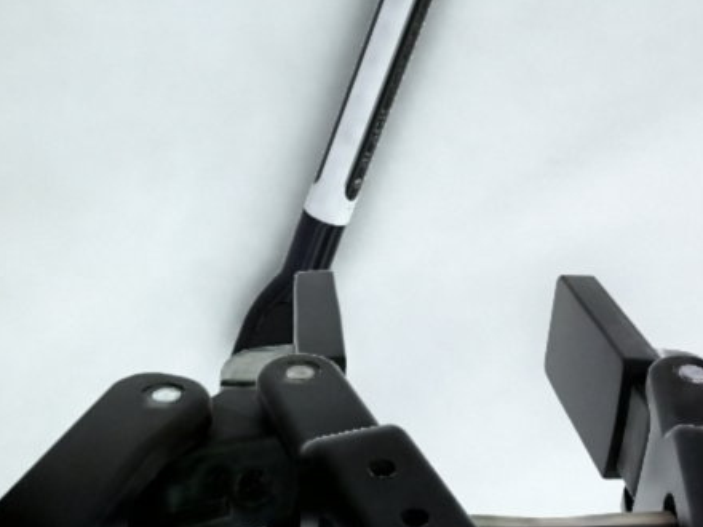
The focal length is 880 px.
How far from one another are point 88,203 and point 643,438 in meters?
0.133

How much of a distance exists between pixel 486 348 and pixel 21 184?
0.118 meters

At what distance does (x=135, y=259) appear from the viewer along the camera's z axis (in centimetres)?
21.0

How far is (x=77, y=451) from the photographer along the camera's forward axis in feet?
0.337

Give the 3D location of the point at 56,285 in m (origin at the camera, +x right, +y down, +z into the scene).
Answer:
(-0.070, 0.005, 0.211)

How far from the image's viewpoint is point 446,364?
225mm

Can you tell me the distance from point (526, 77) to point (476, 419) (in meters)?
0.089

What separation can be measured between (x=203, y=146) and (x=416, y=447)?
0.118 metres

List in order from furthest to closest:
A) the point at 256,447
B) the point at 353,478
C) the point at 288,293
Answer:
the point at 288,293 → the point at 256,447 → the point at 353,478

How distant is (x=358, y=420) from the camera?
0.111 m

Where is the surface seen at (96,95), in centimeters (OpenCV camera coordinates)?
(-5.6, -3.7, 19.5)

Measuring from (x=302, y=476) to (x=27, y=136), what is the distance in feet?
0.414

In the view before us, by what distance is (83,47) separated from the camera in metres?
0.191

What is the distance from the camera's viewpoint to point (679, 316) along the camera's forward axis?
0.224 meters

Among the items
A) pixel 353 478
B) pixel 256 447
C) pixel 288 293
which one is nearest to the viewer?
pixel 353 478

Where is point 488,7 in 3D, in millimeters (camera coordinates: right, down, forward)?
(29, -55, 192)

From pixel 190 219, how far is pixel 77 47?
4.5 cm

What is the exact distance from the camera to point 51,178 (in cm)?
20.1

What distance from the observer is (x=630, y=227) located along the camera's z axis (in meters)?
0.214

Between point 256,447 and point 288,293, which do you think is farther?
point 288,293

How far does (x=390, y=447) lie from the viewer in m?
0.099
